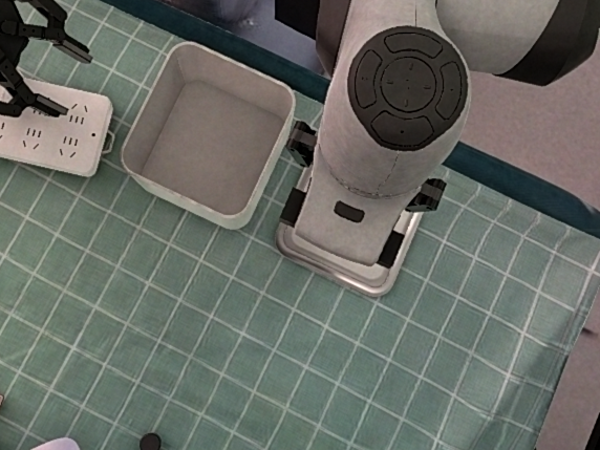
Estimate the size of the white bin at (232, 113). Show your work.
Actual size ≈ 15.8 cm
Edges: (175, 204), (242, 64)
Apparent size = √((242 - 175)² + (204 - 64)²) = 155 px
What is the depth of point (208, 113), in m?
1.068
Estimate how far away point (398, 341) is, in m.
1.009
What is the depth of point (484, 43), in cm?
59.3
